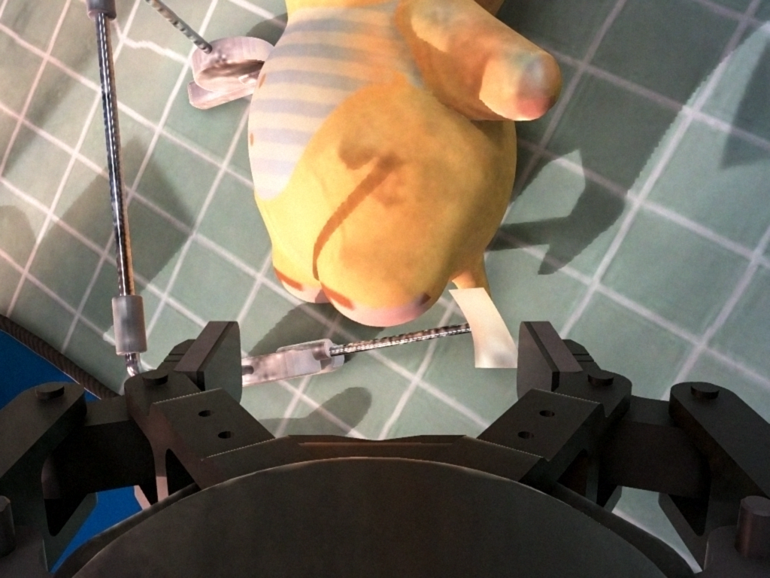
[request] does the tool need to go right to center on the yellow plush toy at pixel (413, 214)
(Y/N)
[reply] Y
[request] displacement to the spot at pixel (108, 46), fingertip origin, gripper axes
[reply] Left: 8.9 centimetres, up: 7.9 centimetres, forward: 7.4 centimetres
[request] Which way should you move, and how far in each direction, so you point directly at the spot at pixel (302, 255)?
[reply] Left: 2.8 centimetres, up: 0.8 centimetres
[request] sideways + vertical offset from gripper axis to the spot at pixel (256, 41)
[reply] Left: 5.6 centimetres, up: 8.5 centimetres
